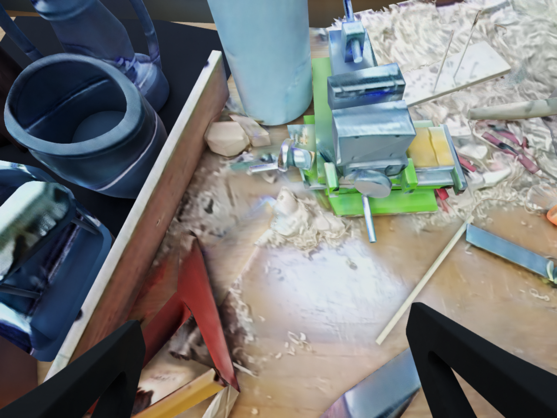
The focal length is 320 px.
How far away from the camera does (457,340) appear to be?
82 millimetres

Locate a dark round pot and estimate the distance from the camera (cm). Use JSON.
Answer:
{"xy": [71, 103], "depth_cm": 44.5}

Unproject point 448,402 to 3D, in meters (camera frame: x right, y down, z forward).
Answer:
(0.047, 0.053, 0.089)

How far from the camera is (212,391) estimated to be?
310mm

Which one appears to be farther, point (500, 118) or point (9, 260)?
point (500, 118)

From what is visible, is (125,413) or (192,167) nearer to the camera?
(125,413)

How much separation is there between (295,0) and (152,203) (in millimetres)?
262

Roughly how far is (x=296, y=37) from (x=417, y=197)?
0.796ft

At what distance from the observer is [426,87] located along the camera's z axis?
0.466 m

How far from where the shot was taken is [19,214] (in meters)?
0.306

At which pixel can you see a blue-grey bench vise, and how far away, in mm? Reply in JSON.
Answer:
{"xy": [386, 173], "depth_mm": 369}

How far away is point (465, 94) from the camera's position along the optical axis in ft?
1.505

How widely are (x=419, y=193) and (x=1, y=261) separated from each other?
446 mm

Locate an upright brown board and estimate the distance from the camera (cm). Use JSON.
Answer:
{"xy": [127, 247], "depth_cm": 32.4}

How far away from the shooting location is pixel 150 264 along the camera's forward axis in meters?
0.420

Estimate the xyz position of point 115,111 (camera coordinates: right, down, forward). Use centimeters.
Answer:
(-23.7, -14.2, 47.1)

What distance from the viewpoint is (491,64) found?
1.506ft

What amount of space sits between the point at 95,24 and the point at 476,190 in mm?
529

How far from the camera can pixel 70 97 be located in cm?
43.9

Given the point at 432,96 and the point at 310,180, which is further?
the point at 432,96
